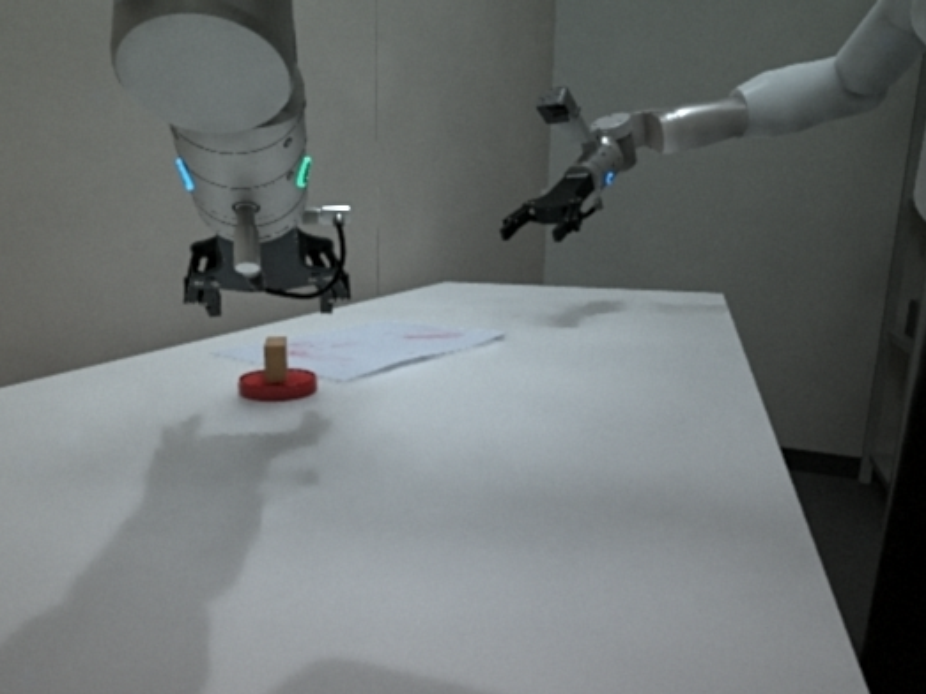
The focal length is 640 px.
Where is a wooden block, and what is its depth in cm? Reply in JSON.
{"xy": [275, 349], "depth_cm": 49.9}
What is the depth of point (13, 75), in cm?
55.0
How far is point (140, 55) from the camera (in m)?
0.193
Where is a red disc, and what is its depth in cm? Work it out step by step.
Location: (278, 392)
Opposite edges: (237, 385), (318, 385)
Size in pixels = 318 - 237 = 81 px
True size: about 6.4 cm
Depth = focal length * true size / size in pixels = 640 * 6.4 / 81 = 50.6 cm
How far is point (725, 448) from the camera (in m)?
0.394
